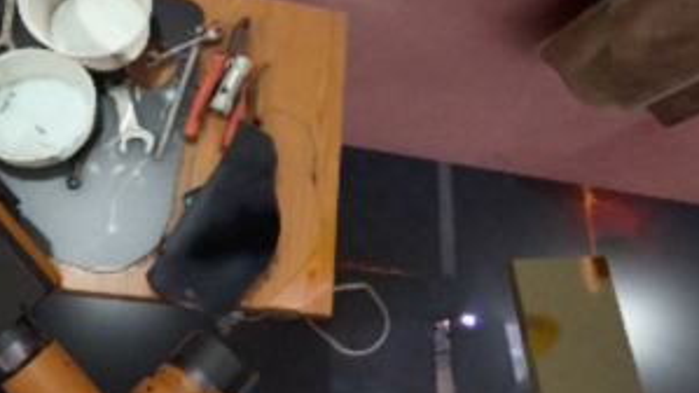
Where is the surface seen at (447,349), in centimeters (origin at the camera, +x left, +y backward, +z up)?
(-25.1, -153.8, -40.0)

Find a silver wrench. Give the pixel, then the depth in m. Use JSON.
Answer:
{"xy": [120, 94], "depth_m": 0.648}

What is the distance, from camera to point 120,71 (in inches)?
26.09

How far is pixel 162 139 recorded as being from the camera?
2.134ft

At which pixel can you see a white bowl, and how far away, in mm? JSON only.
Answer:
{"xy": [47, 94], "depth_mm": 622}

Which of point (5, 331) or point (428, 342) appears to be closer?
point (5, 331)

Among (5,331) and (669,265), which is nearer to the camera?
(5,331)

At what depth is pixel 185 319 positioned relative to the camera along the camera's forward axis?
1.322 meters

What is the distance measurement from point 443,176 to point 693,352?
925 millimetres

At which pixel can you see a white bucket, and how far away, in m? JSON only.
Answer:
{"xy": [80, 3], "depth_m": 0.654}

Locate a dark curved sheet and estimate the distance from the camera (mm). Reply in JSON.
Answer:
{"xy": [223, 209], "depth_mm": 623}

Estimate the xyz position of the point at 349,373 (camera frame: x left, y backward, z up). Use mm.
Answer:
(15, -1431, -439)

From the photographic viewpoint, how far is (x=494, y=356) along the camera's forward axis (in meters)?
1.580

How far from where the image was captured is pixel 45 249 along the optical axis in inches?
23.06

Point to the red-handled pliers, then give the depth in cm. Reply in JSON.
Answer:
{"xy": [195, 118], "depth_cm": 66.7}

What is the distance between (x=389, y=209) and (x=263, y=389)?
594 millimetres

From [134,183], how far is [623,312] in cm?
160.6

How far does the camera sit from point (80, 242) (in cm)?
60.0

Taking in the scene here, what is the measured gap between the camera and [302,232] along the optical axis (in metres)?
0.709

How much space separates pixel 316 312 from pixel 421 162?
1040mm

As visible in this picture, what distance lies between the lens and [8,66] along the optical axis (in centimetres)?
58.4

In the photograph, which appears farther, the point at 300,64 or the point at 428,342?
the point at 428,342
